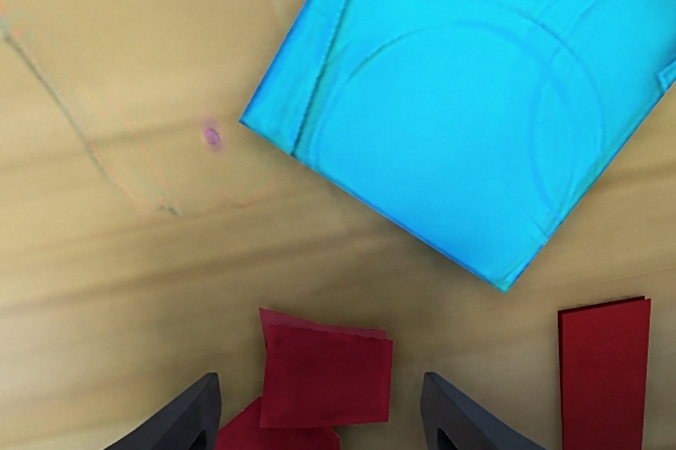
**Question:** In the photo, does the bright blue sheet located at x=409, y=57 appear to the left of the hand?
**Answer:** No

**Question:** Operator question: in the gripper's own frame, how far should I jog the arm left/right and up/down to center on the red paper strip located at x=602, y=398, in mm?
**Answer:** 94 millimetres right, then 14 millimetres down

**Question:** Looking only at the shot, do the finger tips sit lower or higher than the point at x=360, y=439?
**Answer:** Higher

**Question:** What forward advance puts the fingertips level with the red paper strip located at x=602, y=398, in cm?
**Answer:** About 0.8 centimetres

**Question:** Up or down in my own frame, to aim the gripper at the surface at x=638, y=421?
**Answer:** Down

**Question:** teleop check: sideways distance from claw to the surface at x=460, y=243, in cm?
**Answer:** 4.0 centimetres right

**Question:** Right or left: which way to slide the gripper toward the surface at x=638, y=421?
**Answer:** Right

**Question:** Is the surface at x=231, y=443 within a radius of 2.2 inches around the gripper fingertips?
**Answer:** Yes

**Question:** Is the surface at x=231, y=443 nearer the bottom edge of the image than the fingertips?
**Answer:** Yes

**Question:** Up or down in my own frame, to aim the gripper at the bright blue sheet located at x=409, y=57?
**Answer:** Up

